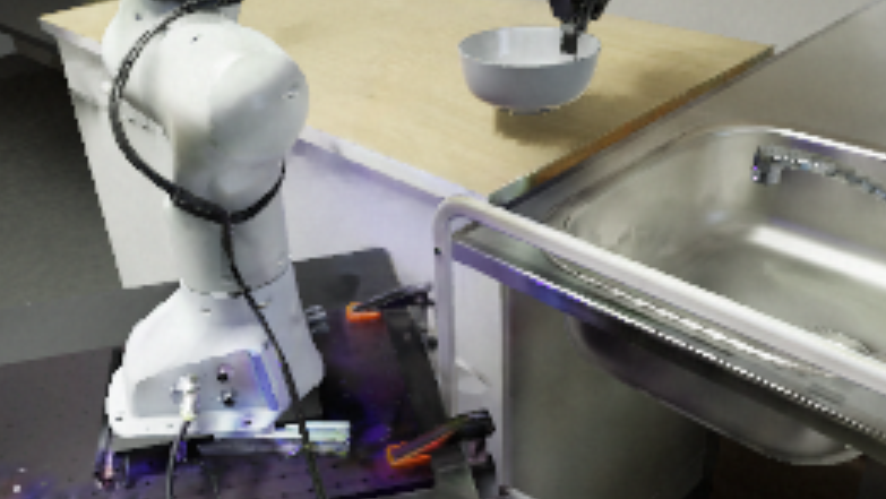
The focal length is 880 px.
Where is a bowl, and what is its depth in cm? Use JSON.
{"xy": [527, 52], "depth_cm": 117.6}
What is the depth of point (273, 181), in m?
0.781
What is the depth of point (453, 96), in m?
1.256
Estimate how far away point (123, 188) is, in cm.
187.8
